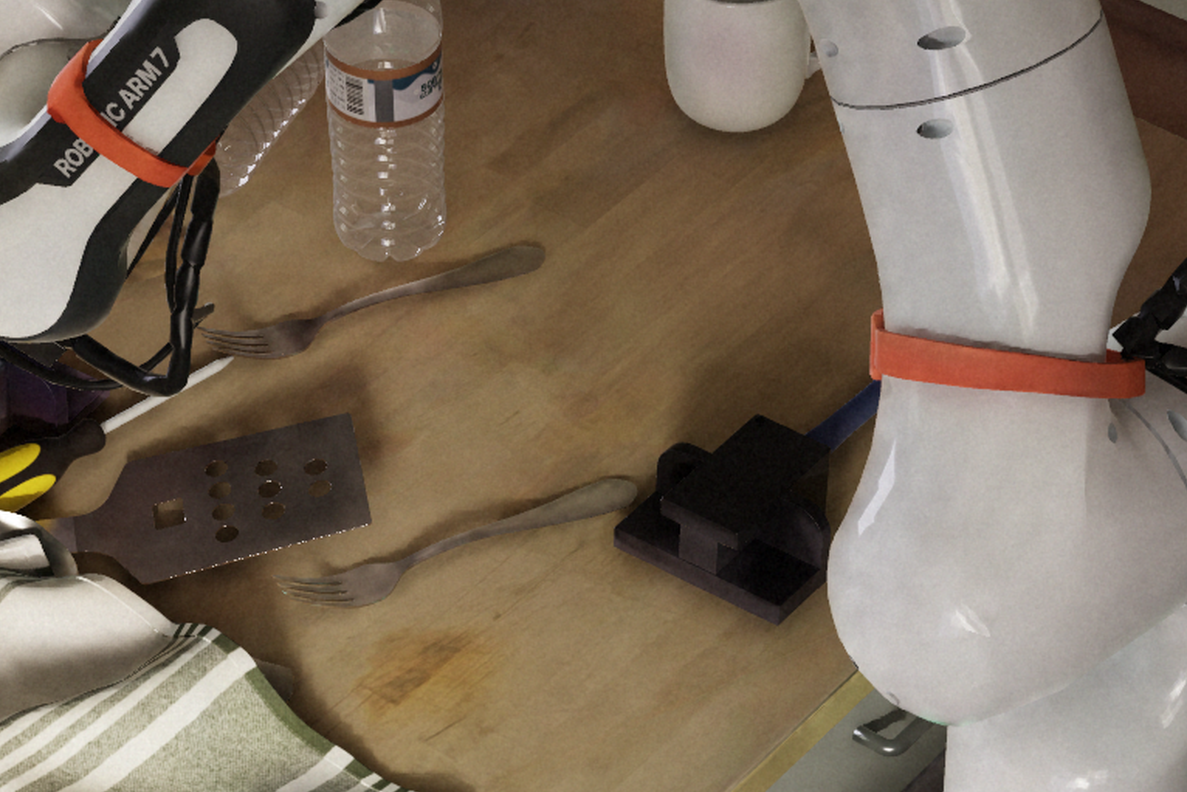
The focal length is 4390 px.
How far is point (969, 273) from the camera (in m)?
1.672
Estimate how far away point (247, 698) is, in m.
2.093
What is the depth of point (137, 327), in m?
2.329
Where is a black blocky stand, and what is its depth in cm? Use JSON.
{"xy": [693, 526], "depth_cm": 215.8}
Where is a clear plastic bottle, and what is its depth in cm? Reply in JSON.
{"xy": [368, 72], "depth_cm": 227.1}
